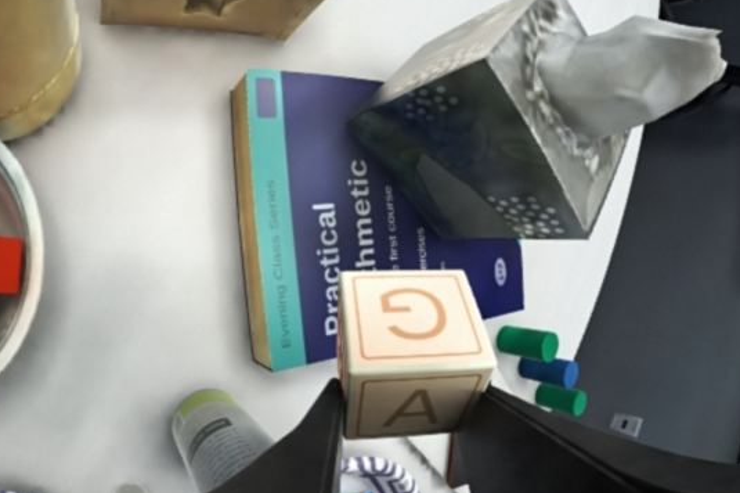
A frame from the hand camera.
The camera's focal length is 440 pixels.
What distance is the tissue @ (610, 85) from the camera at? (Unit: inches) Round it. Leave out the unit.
6
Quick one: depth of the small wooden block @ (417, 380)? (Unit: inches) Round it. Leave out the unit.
3
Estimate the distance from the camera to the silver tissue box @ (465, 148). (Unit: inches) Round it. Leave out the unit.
9
